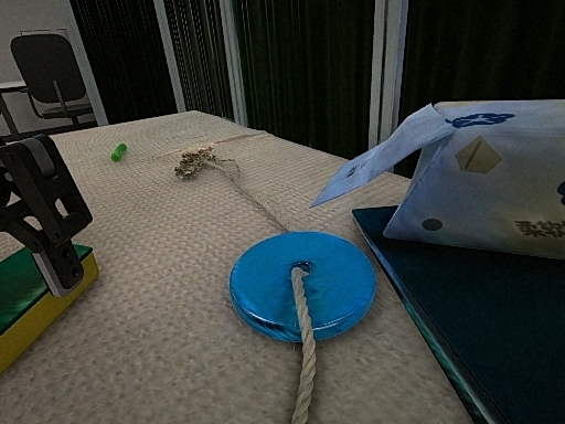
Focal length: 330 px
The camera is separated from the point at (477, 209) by 230 millimetres.
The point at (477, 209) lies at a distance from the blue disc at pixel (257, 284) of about 163 millimetres.
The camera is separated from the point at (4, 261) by 257 millimetres.
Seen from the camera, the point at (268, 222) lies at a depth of 336 millimetres.
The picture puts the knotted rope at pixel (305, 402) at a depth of 157 millimetres.
